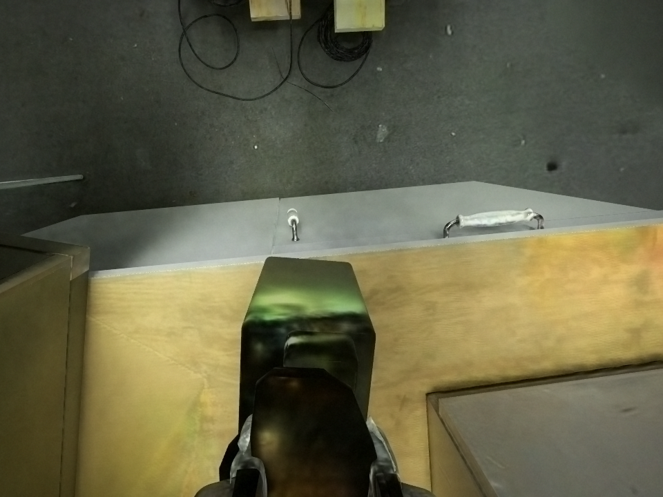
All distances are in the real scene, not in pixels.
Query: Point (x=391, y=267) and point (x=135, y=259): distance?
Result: 38.9 centimetres
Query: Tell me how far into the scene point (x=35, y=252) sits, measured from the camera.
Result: 36.9 centimetres
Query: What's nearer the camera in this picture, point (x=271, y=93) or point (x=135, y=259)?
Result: Point (x=135, y=259)
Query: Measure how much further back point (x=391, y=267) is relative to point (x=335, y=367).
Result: 32.5 centimetres
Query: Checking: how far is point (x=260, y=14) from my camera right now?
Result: 106.1 centimetres
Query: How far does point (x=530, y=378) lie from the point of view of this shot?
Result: 51.5 centimetres
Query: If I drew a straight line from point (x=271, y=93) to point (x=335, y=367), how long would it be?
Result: 123.1 centimetres
